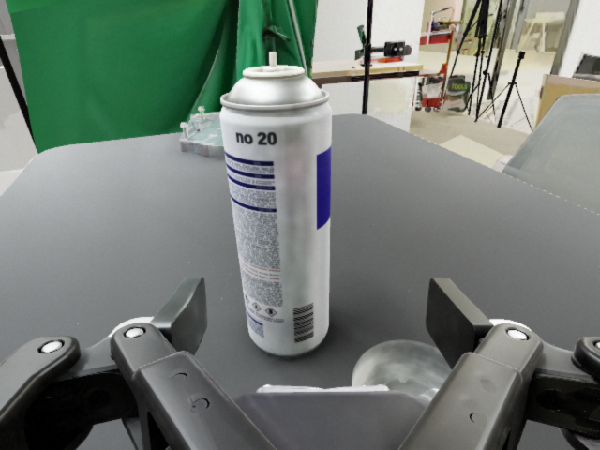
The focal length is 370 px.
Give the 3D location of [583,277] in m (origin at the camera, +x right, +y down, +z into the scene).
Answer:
(0.247, 0.045, 0.319)

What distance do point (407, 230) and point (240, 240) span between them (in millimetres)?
235

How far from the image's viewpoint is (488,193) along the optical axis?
0.471 metres

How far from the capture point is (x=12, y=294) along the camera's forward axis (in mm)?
320

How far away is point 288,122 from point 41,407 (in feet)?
0.449

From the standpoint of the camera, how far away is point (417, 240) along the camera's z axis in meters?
0.378

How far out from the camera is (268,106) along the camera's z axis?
0.552 feet

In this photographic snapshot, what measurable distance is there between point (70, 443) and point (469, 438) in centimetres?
9.1

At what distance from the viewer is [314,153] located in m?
0.185

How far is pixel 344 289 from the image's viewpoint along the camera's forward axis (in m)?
0.314

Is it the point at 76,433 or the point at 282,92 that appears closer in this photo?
the point at 76,433

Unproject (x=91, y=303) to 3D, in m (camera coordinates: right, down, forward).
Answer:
(-0.175, 0.066, 0.307)

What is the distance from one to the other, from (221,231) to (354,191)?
0.187 meters

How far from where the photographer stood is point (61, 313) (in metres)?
0.297

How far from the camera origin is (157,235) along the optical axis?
15.81 inches

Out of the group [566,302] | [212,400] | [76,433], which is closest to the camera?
[212,400]

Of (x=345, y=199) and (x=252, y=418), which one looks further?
(x=345, y=199)
